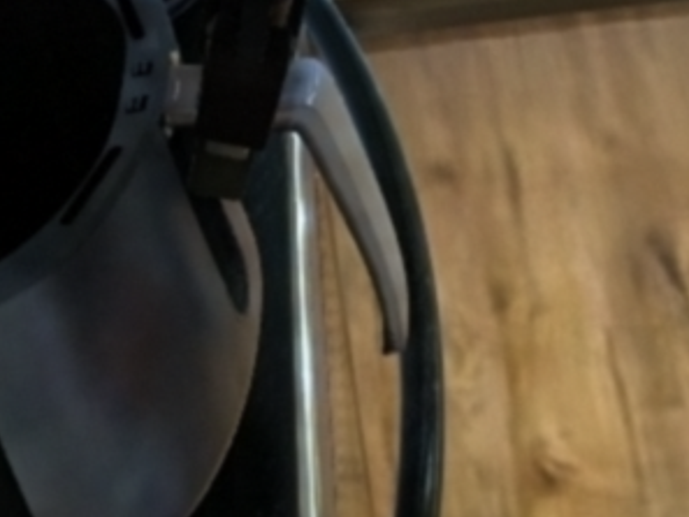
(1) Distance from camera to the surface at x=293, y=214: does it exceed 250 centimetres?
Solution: nope
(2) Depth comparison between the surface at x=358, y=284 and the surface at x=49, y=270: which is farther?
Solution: the surface at x=358, y=284
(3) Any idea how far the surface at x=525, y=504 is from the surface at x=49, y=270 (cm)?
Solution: approximately 158.0 centimetres
